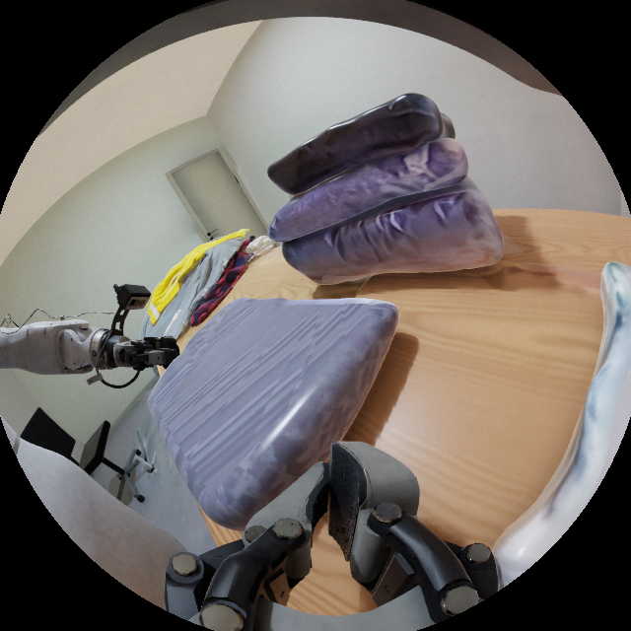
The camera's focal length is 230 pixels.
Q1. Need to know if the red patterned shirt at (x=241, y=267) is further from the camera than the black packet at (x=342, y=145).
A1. yes

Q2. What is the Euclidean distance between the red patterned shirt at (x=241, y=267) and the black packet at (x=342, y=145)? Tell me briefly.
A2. It comes to 65.8cm.

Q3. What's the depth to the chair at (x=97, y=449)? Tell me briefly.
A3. The depth is 83.9cm.

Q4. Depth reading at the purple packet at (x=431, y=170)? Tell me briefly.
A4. The depth is 16.9cm.

